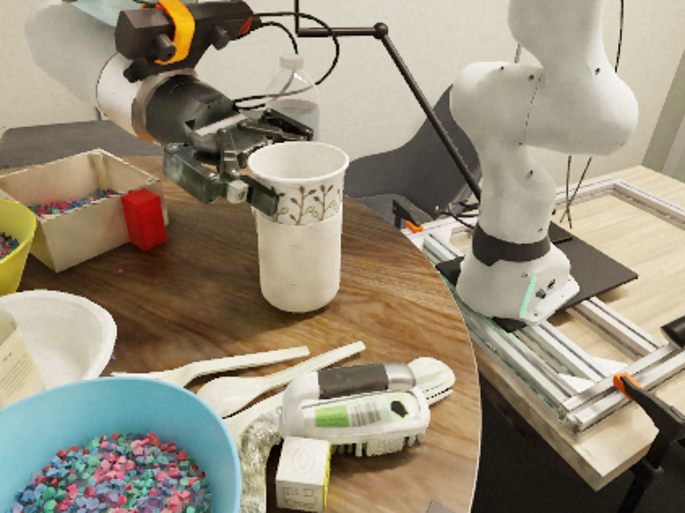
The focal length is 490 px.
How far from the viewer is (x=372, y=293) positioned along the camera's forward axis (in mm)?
516

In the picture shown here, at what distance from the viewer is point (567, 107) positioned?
589 millimetres

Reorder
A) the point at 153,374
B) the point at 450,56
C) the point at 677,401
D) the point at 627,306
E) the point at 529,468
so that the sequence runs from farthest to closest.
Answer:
1. the point at 450,56
2. the point at 529,468
3. the point at 627,306
4. the point at 677,401
5. the point at 153,374

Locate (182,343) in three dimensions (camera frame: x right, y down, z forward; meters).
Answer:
(-0.139, 0.073, 0.453)

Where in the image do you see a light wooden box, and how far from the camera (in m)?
(56,252), 0.518 m

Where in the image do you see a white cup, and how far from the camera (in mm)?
(296, 258), 442 mm

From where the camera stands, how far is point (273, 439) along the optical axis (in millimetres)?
365

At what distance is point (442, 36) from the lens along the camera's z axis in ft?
6.49

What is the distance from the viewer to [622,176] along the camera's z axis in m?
1.38

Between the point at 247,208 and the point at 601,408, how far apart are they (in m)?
0.54

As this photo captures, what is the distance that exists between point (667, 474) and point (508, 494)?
50.6cm

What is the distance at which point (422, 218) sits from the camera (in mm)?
2024

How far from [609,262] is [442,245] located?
32.5 centimetres

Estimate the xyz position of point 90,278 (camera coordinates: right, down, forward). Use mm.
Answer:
(-256, 19, 524)

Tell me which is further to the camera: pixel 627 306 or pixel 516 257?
pixel 627 306

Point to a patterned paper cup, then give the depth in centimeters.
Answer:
[314, 193], 40.7 centimeters

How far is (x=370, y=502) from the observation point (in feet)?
1.11

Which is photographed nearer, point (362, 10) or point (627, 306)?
point (627, 306)

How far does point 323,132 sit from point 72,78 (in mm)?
1605

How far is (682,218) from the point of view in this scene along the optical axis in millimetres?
1122
